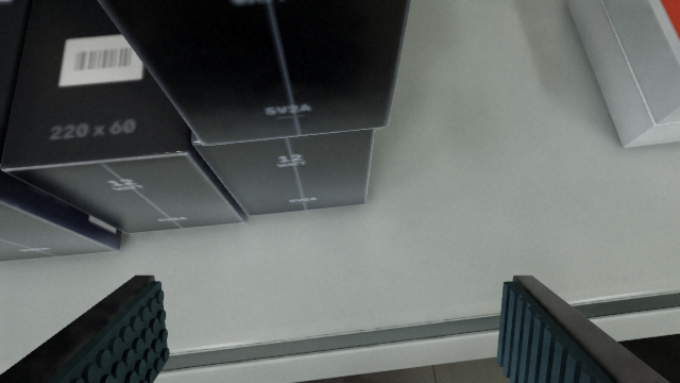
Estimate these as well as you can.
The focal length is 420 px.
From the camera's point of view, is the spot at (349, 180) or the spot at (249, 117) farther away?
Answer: The spot at (349, 180).
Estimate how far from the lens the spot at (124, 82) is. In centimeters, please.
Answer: 17.7 cm.
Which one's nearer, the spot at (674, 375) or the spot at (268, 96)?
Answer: The spot at (268, 96).
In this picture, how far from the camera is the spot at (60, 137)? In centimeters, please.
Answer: 16.8 cm.
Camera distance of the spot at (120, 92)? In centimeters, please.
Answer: 17.5 cm.
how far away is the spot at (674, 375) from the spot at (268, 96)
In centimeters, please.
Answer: 114.9 cm.
